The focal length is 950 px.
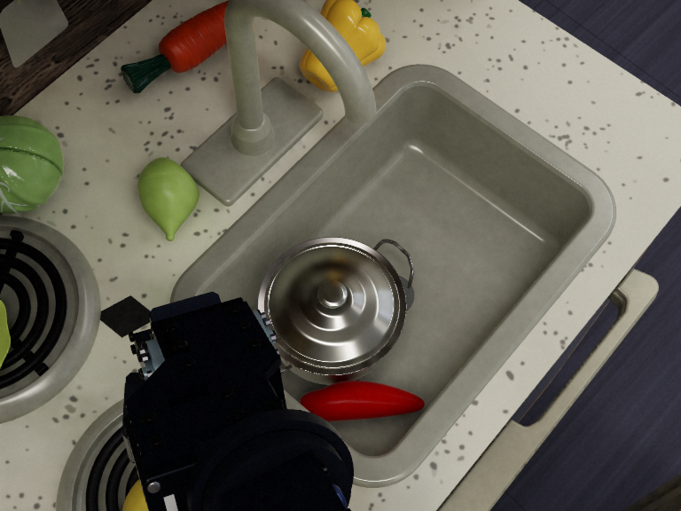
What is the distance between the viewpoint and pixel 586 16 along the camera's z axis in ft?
4.63

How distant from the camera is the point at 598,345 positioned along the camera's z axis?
74.5 cm

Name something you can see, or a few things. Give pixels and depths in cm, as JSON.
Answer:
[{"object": "carrot", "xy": [205, 29], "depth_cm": 66.0}, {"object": "silver pot lid", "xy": [333, 302], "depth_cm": 60.5}, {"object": "green pear", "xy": [161, 184], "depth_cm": 61.6}]

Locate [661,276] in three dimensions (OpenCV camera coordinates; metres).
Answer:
(0.415, 0.027, 1.235)

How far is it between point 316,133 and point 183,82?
10.3 cm

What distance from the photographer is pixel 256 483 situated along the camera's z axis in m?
0.26

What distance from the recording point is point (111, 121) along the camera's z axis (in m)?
0.66

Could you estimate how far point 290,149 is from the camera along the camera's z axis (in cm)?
65.3

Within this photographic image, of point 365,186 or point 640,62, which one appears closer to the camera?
point 365,186

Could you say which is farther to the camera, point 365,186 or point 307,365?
point 365,186

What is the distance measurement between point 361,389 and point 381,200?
0.16 metres

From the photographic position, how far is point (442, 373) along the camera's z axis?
656mm

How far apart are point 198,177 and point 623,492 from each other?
723mm

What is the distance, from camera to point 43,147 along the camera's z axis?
0.60 meters

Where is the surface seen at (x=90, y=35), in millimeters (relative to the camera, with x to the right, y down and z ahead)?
(-177, -155, 674)

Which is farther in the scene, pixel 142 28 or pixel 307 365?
pixel 142 28

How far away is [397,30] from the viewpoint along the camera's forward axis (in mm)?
698

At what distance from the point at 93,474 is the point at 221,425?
28.9cm
